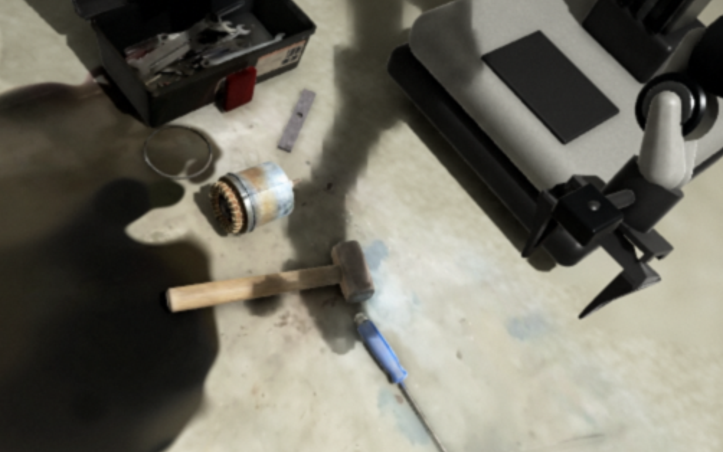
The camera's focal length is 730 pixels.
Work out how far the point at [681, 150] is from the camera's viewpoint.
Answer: 62.1 cm, roughly.
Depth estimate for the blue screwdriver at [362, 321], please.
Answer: Around 107.0 cm.
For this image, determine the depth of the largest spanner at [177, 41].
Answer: The largest spanner at [177, 41] sits about 123.3 cm away.
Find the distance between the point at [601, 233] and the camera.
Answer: It's 59.4 cm away.
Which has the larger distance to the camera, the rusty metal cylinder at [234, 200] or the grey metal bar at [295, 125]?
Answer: Looks like the grey metal bar.
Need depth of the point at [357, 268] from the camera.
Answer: Around 109.3 cm.
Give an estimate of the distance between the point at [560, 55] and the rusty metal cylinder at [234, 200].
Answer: roughly 60.4 cm
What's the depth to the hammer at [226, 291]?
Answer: The depth is 102.6 cm.
